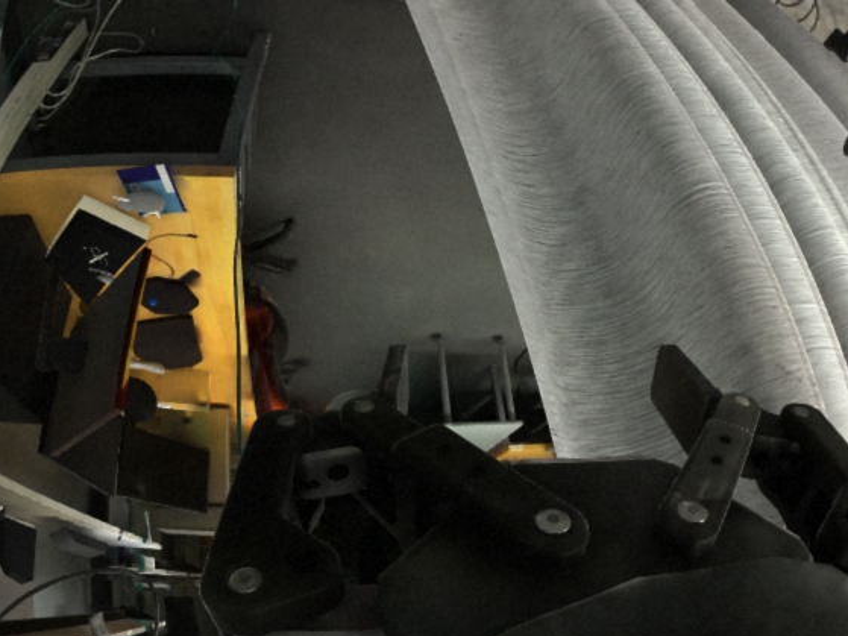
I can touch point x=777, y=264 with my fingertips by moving 18 cm right, 2 cm up and 11 cm forward.
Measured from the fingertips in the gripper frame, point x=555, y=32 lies 7 cm right, 18 cm up and 30 cm forward.
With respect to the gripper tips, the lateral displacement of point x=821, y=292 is 25 cm right.
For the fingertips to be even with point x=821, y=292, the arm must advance 12 cm.
